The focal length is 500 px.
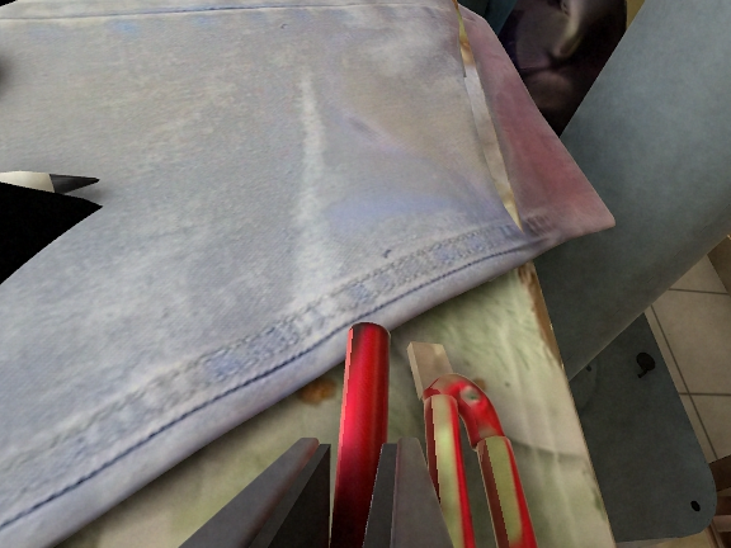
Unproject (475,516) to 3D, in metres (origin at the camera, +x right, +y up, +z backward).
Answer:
(0.027, -0.060, -0.120)

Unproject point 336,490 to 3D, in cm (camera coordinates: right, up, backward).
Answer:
(-0.5, -4.3, -9.9)

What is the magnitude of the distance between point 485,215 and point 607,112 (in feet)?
0.803

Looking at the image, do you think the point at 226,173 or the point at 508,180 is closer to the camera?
the point at 226,173

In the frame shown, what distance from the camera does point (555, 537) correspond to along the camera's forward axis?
12.0cm

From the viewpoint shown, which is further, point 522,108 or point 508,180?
point 522,108

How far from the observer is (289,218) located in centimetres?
16.2

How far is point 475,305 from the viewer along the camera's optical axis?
0.159 m

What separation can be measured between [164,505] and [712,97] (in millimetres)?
353

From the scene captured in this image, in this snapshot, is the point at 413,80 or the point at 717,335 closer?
the point at 413,80

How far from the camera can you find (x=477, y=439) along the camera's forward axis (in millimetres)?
119

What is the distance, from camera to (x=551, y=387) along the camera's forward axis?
14.5 centimetres

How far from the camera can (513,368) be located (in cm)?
14.7

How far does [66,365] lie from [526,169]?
19.1 cm

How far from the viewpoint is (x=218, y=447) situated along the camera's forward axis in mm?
121

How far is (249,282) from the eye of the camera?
14.5cm

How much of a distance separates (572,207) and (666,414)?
557mm
